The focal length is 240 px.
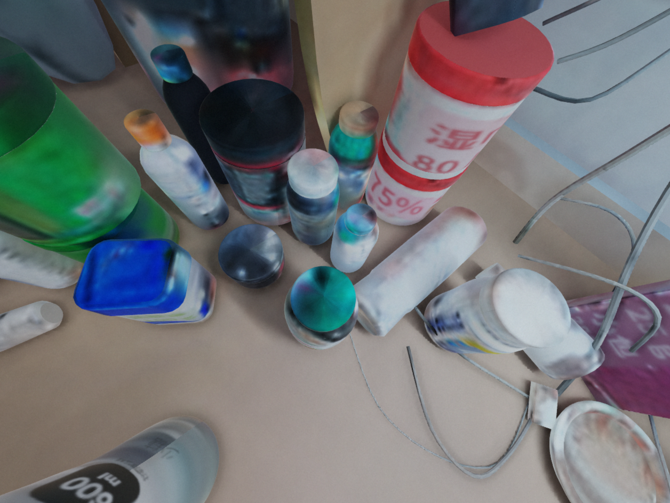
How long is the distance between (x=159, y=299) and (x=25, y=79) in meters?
0.13

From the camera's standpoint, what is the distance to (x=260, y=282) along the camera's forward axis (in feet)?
0.77

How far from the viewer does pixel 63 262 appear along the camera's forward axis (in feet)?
0.74

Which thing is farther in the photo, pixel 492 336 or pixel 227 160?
pixel 227 160

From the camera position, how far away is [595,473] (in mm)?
212

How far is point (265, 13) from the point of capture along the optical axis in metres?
0.26

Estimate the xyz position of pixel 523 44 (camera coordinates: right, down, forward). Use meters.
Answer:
(0.125, -0.137, 0.159)

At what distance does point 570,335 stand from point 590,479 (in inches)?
4.87

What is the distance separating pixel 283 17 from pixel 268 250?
0.29 meters

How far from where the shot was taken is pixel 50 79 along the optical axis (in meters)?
0.14

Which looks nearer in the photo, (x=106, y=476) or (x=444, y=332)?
(x=106, y=476)

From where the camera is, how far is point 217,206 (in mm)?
260

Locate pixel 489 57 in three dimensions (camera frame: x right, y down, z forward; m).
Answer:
(0.096, -0.120, 0.149)

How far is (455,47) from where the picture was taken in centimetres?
15.1

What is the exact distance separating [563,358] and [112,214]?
39.2 centimetres

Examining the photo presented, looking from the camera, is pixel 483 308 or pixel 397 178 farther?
pixel 397 178

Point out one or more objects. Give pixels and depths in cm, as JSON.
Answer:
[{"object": "small white bottle", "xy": [170, 172], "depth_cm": 19.5}]

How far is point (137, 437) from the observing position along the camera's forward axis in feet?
0.52
